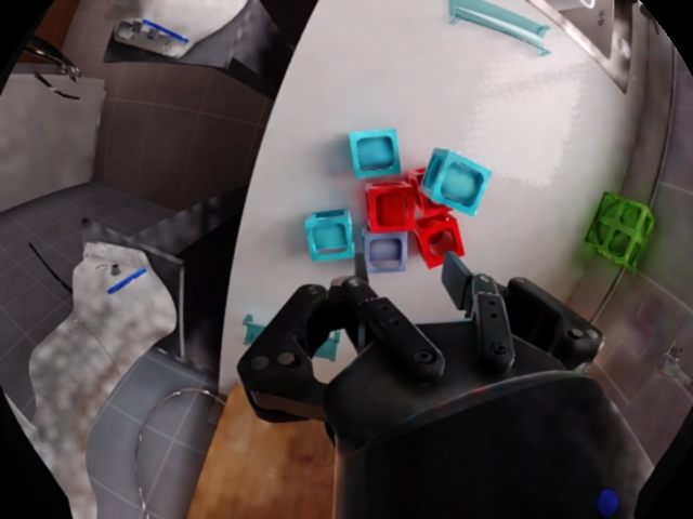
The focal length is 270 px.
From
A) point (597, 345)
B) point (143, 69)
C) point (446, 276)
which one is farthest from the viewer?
point (143, 69)

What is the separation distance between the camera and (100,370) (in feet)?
0.657

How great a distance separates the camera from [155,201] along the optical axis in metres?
1.105

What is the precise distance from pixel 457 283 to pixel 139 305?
38.0 cm

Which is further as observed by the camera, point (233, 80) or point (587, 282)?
point (233, 80)

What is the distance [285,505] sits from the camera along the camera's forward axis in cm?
26.8

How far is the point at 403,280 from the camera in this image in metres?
0.343

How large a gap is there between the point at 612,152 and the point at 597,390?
1.550 feet

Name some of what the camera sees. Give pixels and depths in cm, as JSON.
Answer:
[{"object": "turquoise cube", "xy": [453, 171], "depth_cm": 20.8}, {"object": "translucent teal holder", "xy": [485, 15], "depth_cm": 19.7}, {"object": "red cube", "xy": [393, 197], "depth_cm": 26.2}, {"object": "purple cube", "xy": [375, 249], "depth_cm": 28.4}, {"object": "green block", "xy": [635, 226], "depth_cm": 21.8}]

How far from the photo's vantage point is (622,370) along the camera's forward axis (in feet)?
0.710

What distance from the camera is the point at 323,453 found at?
361 mm

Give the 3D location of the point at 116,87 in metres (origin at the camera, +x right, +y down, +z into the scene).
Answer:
(-1.216, -0.913, 0.843)

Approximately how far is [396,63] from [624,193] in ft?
1.390

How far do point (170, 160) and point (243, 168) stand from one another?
1.297 ft

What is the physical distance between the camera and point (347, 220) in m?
0.266

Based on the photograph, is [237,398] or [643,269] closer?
[643,269]

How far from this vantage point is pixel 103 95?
2.751 ft

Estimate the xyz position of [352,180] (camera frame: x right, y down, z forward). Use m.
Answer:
(0.007, -0.089, 0.294)
